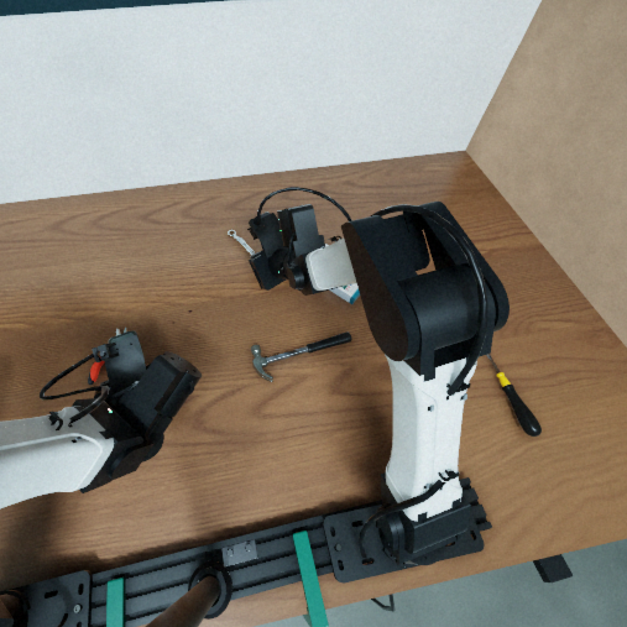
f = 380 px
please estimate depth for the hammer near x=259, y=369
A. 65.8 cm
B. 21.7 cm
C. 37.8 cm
A.
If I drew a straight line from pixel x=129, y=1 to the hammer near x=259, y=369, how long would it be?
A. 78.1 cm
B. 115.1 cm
A.
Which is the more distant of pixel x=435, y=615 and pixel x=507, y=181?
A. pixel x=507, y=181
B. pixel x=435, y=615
B.
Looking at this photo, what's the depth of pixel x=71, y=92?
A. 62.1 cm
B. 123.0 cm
A.
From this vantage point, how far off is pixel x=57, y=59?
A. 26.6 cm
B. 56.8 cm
B.
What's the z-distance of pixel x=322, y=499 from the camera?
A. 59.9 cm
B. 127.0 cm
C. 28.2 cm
A.
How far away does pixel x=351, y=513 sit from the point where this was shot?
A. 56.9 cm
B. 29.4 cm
A.
